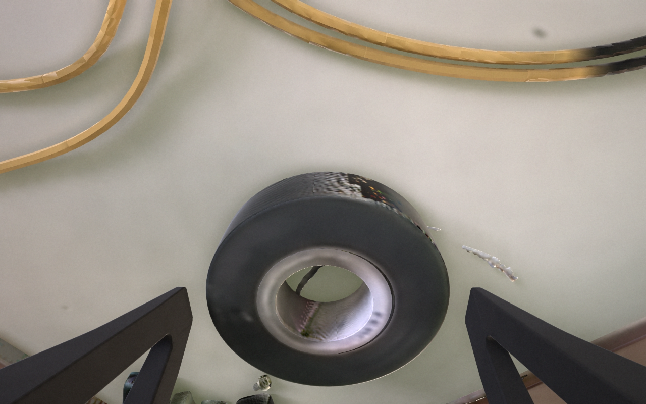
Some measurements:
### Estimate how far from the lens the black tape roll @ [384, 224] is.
The camera is separated from the black tape roll @ [384, 224] by 3.9 inches.

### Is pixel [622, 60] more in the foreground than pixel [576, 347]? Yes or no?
no

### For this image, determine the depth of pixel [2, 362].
Pixel [2, 362] has a depth from the camera of 5.7 inches.

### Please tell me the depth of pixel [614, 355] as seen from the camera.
The camera depth at pixel [614, 355] is 2.7 inches.

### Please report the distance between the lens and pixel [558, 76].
Pixel [558, 76] appears at a camera distance of 3.8 inches.

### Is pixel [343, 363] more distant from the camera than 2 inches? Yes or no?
yes

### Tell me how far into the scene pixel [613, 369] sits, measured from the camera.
Pixel [613, 369] lies at roughly 2.5 inches from the camera.

